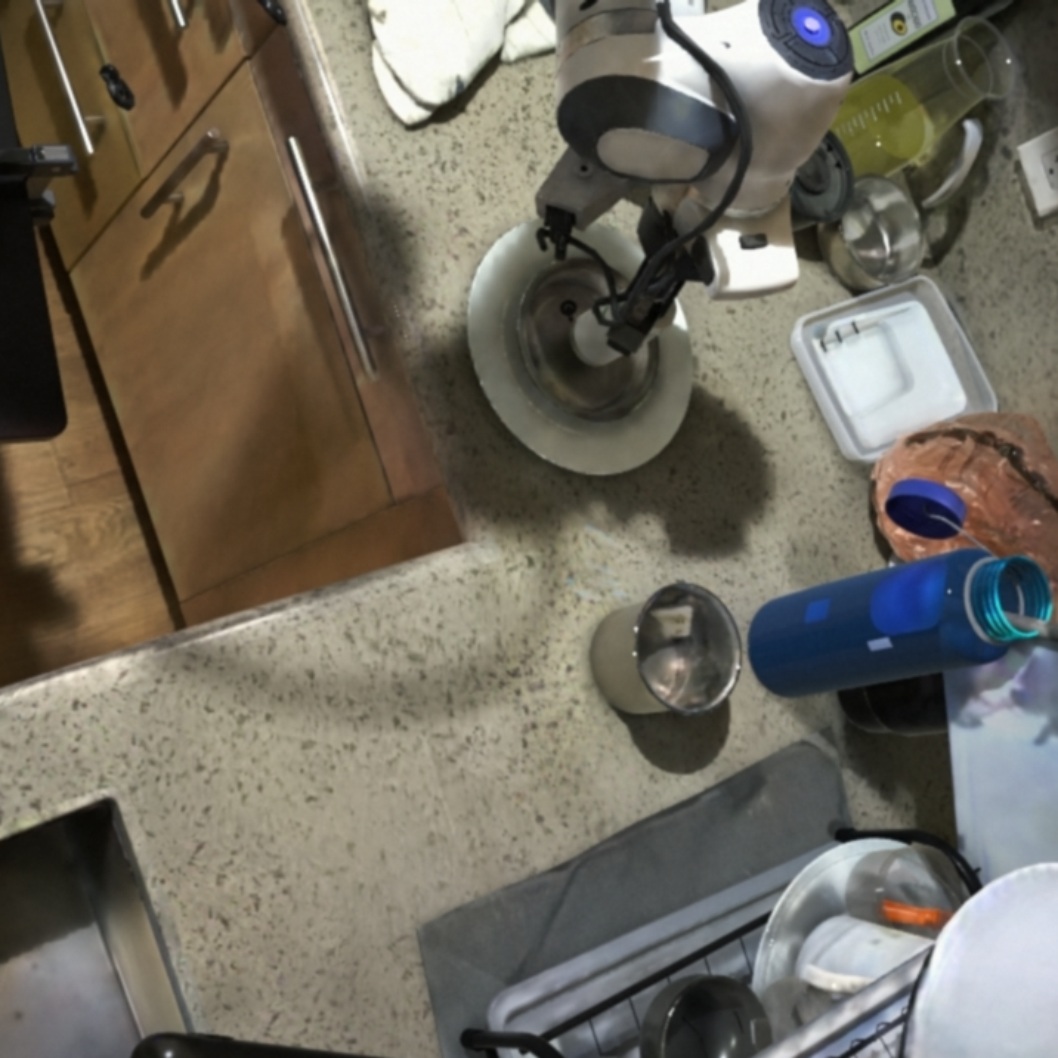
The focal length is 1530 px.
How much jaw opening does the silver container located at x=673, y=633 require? 0.12 m, roughly.
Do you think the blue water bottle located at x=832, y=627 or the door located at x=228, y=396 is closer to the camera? Pretty sure it's the blue water bottle.
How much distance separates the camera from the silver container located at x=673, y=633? It's roughly 1.30 m from the lens.
